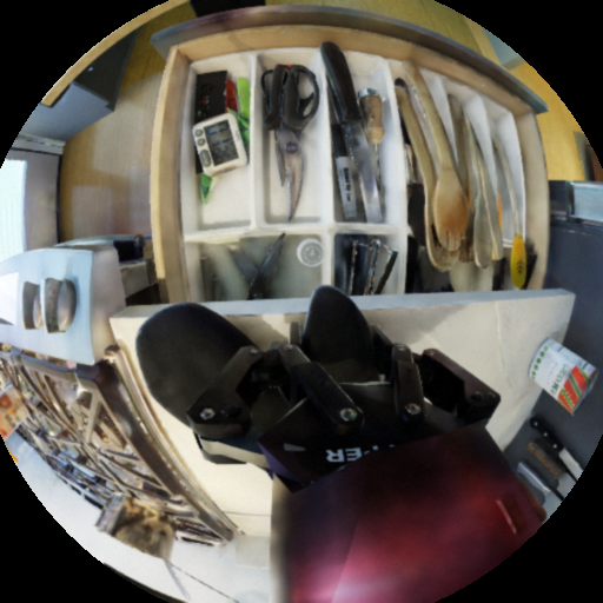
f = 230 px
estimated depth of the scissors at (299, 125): 0.229 meters.
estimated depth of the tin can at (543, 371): 0.183 meters.
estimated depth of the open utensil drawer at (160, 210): 0.202 meters.
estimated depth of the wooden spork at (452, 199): 0.222 meters.
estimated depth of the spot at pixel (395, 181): 0.254 meters.
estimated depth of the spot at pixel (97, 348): 0.146 meters.
